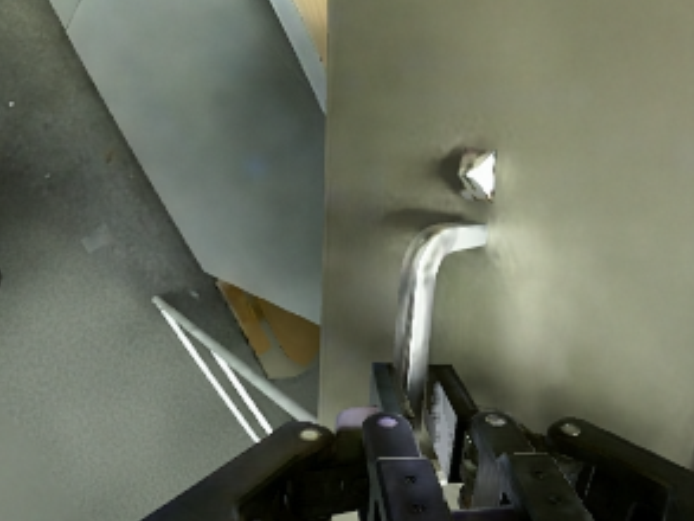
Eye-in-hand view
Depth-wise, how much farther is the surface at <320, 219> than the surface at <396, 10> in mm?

Roughly 392 millimeters farther from the camera.

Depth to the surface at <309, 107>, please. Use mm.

470 millimeters.

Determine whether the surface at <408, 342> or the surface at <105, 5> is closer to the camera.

The surface at <408, 342>.

